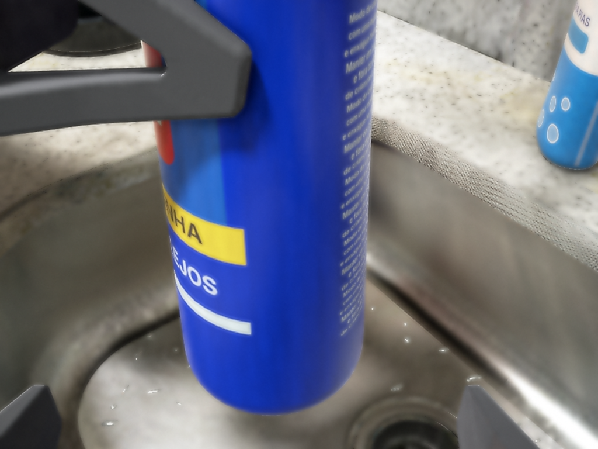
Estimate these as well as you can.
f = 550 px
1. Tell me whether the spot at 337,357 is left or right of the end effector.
right
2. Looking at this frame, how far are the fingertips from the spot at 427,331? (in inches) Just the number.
12.7
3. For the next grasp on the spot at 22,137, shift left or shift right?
left
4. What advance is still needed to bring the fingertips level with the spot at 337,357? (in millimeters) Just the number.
41
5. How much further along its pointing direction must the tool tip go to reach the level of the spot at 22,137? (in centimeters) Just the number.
27.1
